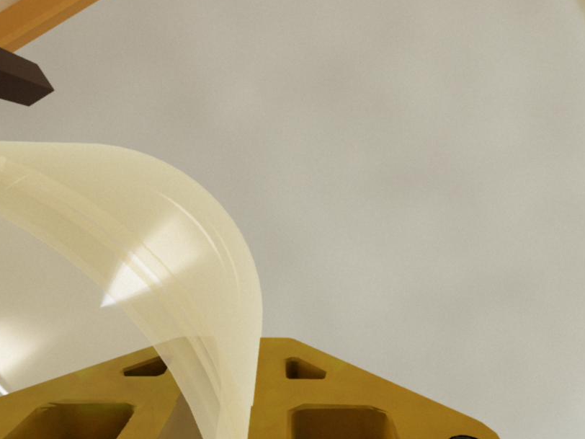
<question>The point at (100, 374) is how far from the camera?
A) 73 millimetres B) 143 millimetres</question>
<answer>A</answer>
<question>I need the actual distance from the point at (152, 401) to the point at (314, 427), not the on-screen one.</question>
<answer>19 millimetres.</answer>
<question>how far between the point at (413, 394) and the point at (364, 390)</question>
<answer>6 millimetres.</answer>
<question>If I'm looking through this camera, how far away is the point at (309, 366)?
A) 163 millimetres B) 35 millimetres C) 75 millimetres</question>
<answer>C</answer>
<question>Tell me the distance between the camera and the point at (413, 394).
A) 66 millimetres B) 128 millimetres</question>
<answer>A</answer>
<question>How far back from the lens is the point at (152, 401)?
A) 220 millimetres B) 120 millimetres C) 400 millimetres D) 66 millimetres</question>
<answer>D</answer>
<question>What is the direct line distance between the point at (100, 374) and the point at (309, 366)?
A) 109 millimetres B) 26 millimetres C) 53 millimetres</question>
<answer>B</answer>
